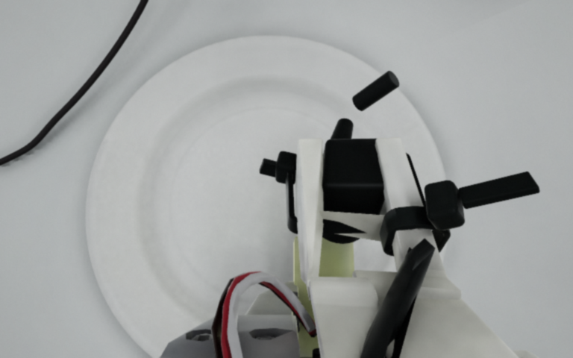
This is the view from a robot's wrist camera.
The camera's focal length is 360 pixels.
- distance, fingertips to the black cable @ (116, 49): 14.4 centimetres.
